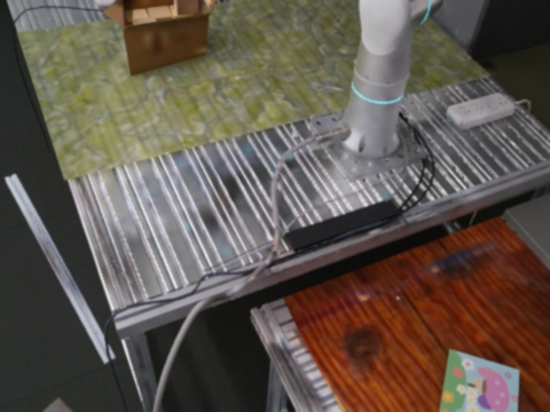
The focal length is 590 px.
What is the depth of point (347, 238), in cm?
130.1
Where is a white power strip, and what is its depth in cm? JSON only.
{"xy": [502, 105], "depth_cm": 161.8}
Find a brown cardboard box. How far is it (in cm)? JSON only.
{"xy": [147, 45], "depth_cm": 153.1}
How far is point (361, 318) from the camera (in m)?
1.27
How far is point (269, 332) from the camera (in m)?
1.24
